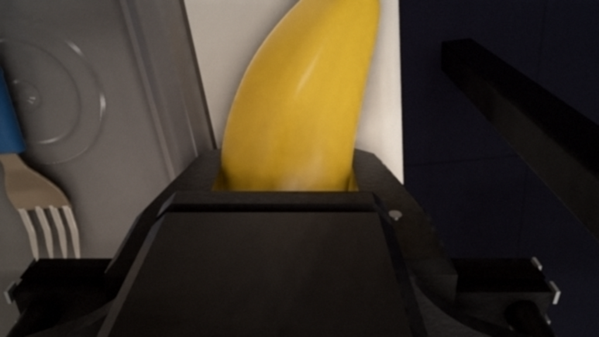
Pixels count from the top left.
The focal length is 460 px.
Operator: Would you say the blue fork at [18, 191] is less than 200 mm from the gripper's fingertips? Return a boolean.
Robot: True
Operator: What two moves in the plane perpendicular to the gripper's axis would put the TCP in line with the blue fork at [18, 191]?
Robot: Left by 120 mm, down by 37 mm
